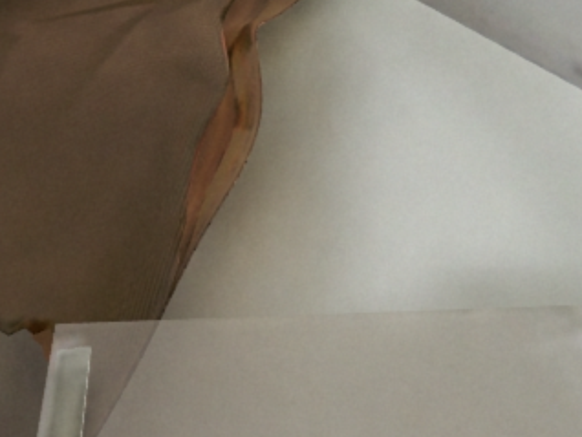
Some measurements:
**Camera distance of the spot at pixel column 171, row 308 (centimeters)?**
20.7

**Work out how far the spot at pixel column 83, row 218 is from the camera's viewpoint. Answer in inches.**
6.4

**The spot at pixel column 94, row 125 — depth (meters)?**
0.178

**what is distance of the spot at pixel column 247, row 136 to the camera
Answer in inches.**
7.9

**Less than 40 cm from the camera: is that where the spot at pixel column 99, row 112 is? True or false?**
true

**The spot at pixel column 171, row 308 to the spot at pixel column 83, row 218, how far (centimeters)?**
4.8

